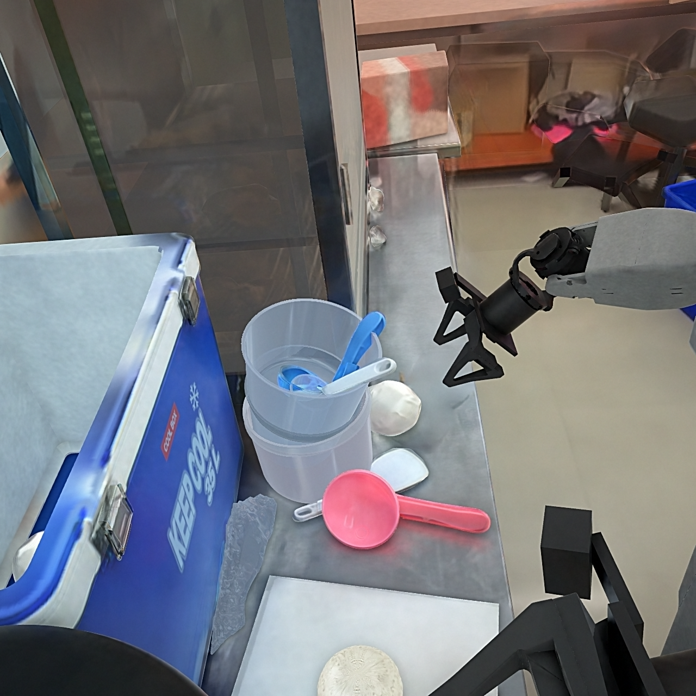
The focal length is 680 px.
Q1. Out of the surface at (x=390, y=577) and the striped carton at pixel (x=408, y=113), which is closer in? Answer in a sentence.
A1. The surface at (x=390, y=577) is closer to the camera.

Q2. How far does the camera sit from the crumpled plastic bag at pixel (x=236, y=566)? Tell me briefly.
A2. Approximately 81.9 cm.

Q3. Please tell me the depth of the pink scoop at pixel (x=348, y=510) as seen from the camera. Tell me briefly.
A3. Maybe 88.9 cm.

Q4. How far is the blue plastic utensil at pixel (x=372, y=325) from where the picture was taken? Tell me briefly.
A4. Roughly 86.2 cm.

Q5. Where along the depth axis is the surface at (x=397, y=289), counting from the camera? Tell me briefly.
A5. Roughly 129.6 cm.

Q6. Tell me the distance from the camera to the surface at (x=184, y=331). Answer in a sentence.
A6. The depth is 74.9 cm.

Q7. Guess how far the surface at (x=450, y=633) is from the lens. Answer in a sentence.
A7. That's 75.7 cm.

